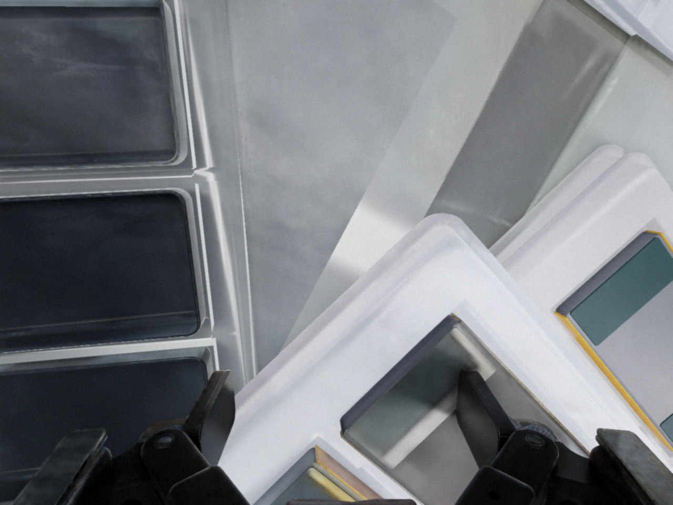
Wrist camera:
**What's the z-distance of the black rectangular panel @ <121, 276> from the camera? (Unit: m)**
0.196m

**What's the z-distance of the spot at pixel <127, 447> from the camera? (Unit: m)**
0.215m

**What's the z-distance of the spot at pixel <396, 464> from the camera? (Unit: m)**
0.158m

